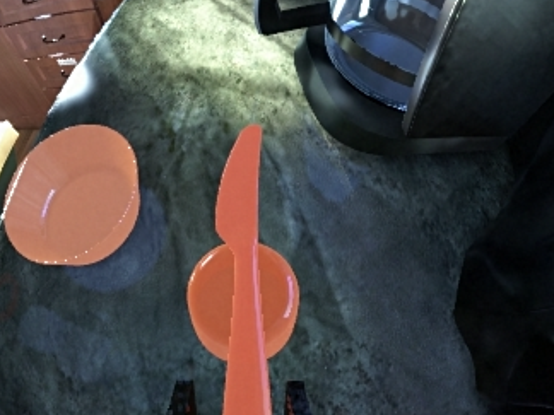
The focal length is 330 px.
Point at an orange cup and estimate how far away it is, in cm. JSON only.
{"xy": [204, 291], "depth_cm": 16.4}
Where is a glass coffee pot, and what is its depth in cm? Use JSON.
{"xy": [394, 16], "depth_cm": 18.2}
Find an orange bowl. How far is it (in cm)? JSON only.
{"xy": [72, 193], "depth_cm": 27.5}
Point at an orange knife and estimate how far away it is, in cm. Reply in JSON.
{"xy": [247, 339], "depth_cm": 14.9}
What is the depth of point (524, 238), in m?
0.24
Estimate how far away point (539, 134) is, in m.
0.28
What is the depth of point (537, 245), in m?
0.23
